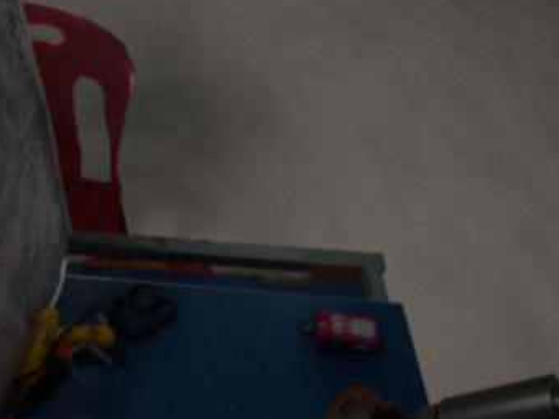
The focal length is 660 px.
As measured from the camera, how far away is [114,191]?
1.837 meters

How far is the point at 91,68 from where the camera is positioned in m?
1.731

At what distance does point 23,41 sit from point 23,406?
0.493 m

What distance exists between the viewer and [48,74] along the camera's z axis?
5.721 feet

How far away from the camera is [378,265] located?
4.179 feet

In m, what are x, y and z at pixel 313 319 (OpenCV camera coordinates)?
(0.059, 0.188, 1.111)

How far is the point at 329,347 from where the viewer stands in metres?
1.081

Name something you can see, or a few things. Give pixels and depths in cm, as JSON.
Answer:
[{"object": "magenta rectangular box", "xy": [346, 332], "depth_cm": 108.0}]

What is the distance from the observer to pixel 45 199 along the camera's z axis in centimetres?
103.8

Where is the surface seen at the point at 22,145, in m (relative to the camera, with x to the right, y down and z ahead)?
(-0.340, -0.083, 0.945)

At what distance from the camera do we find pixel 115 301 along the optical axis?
41.94 inches

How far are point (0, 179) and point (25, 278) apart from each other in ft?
0.527

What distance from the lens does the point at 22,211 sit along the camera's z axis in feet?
3.107
